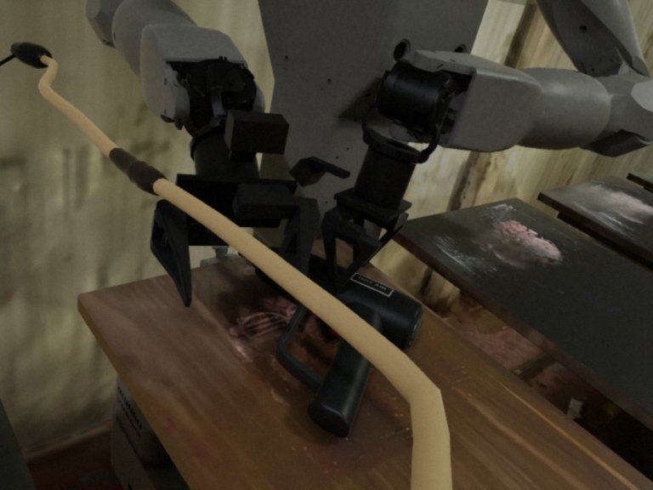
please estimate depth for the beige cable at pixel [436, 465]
10.9 centimeters
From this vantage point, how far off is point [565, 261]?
98.2 centimeters
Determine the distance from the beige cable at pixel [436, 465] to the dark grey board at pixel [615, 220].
127.7 centimeters
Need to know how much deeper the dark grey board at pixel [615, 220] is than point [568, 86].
54.6 centimeters
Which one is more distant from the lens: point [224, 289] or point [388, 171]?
point [224, 289]
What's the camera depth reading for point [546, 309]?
82.2 centimeters
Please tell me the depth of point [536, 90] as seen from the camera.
62.7 centimeters
